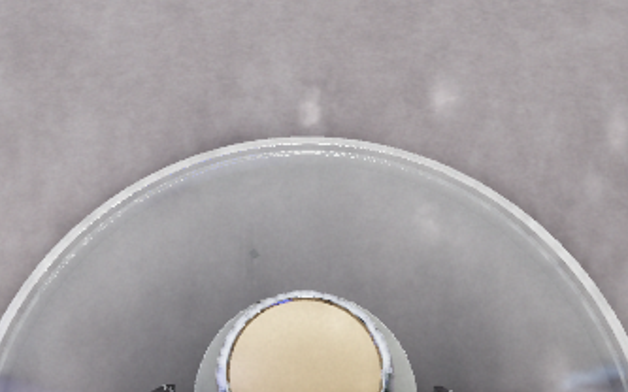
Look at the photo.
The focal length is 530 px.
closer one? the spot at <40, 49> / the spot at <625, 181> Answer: The spot at <625, 181>.
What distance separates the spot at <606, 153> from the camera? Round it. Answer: 25 centimetres.
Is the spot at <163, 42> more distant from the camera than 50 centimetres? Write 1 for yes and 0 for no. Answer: 0
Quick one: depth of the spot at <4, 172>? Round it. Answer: 24 centimetres.
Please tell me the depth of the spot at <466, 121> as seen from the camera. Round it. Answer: 26 centimetres.
